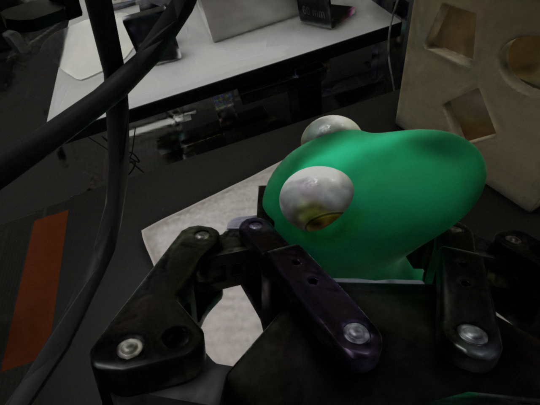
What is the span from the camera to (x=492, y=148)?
250 mm

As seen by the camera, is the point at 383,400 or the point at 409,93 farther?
the point at 409,93

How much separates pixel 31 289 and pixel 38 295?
4.7cm

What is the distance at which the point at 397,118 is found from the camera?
0.327 meters

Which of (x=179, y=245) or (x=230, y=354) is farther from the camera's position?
(x=230, y=354)

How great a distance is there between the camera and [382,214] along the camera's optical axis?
0.363 feet

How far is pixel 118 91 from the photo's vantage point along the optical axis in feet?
0.213

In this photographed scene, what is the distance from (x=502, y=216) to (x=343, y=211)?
20.6cm

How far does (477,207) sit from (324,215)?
0.207m

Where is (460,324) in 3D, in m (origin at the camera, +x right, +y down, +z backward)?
(0.043, 0.028, -0.077)

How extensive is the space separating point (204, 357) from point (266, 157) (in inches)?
10.56

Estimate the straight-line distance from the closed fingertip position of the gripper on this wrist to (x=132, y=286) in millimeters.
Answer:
181

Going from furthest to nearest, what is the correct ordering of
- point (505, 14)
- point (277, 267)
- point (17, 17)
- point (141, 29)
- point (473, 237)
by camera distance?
point (141, 29) > point (505, 14) > point (473, 237) > point (277, 267) > point (17, 17)

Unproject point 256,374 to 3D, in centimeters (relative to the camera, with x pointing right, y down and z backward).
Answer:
(-0.3, 3.6, -7.1)

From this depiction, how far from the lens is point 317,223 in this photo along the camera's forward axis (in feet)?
0.370

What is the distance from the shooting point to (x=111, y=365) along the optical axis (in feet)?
0.227

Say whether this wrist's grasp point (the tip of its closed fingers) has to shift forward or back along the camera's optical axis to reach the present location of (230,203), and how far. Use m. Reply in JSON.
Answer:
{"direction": "forward", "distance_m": 0.118}

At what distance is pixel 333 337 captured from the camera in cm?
7.2

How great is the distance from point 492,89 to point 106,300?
12.53 inches

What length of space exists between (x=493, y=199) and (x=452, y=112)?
76 millimetres

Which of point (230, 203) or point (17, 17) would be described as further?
point (230, 203)

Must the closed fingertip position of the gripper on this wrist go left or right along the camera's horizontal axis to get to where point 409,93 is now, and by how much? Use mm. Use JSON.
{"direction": "right", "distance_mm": 92}

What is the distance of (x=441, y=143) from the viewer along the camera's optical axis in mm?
116

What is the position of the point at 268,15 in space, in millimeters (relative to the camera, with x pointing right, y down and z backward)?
(-2, -385, -694)

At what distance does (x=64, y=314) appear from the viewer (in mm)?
71

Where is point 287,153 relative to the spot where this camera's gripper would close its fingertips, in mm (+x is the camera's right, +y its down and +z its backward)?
(-13, -48, -161)

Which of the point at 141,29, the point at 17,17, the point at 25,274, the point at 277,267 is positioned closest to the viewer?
the point at 17,17
